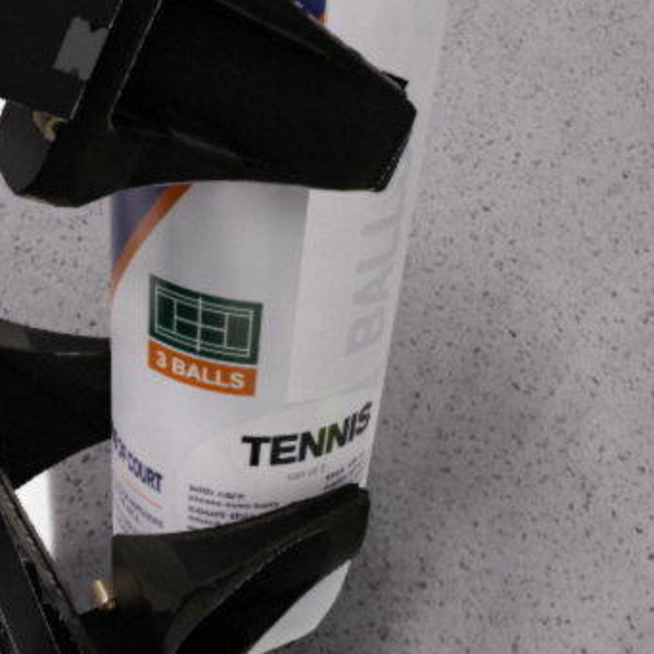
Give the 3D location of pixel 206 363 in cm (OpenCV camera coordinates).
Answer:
(-2.7, 0.8, 21.9)

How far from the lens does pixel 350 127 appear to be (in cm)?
18.0

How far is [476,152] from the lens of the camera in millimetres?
447

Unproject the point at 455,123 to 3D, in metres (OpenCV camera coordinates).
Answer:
(0.063, -0.099, 0.455)

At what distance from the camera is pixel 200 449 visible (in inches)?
9.16

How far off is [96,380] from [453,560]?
15.3cm

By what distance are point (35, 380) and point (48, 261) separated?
0.147 m

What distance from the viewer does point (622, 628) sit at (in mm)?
344

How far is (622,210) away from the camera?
0.434m

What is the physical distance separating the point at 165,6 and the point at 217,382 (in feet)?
0.305

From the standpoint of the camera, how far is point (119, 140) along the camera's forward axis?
0.146 metres

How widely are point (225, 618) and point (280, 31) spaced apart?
145 millimetres

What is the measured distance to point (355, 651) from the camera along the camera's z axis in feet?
1.111

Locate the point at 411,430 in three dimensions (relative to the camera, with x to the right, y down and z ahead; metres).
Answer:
(0.034, 0.042, 0.379)

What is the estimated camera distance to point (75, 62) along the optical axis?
4.88 inches

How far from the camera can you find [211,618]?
0.234m
